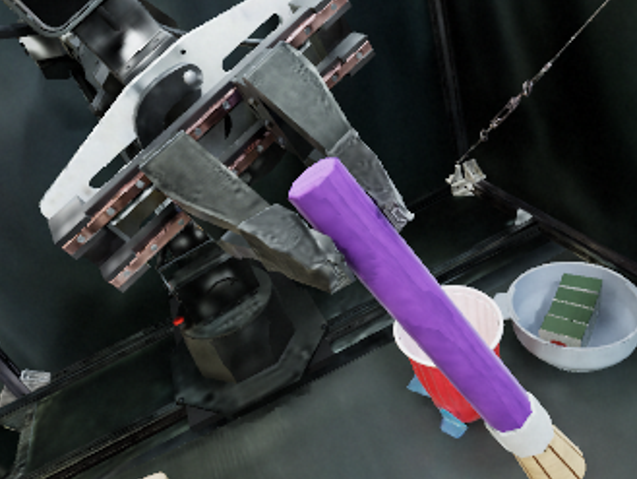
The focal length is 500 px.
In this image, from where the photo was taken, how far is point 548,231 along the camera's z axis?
26.65 inches

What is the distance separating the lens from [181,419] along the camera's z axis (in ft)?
2.011

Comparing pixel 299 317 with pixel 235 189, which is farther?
pixel 299 317

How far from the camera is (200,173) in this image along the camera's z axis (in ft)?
0.517

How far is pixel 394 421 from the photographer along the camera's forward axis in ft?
1.742

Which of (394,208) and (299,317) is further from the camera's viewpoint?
(299,317)

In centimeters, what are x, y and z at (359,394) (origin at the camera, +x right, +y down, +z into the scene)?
(4.4, 17.2, 57.0)

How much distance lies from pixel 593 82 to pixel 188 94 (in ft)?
1.583

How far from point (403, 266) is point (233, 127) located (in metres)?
0.119

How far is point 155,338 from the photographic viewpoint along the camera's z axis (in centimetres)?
74.7

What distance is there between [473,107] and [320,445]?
519mm

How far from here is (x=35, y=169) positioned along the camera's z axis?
616 mm

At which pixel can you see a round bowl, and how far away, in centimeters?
(628, 324), 52.2 centimeters

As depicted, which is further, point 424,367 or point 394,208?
point 424,367

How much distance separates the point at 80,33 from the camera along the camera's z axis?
0.195m

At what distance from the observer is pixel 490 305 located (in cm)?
47.5

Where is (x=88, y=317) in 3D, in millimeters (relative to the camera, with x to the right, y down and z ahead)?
(-332, 110, 719)

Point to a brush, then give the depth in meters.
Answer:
(454, 346), 0.153 meters

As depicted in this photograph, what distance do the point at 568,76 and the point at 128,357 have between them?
682mm
